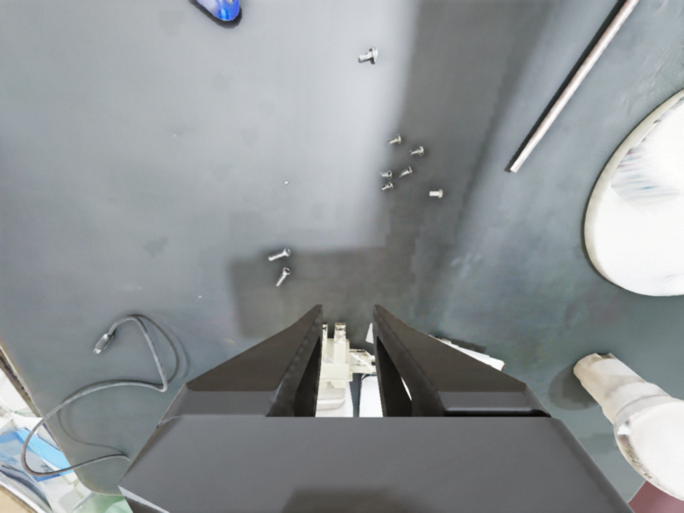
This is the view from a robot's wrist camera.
Which of these two is further from the camera: point [219, 217], point [533, 380]?
point [533, 380]
How long would a straight line from the beige lamp socket seen at [599, 383] to point [277, 422] be?
0.276 metres
Do you think point [209, 12] or the cable seen at [103, 344] is closer to the camera?
point [209, 12]
How far is the beige lamp socket seen at [599, 383] from where the picture was taken?
0.211 metres
Work out how far point [243, 177] is from the camera's viewpoint.
0.179 metres
Which one's nearer, point [277, 422] or point [658, 232]?
point [277, 422]
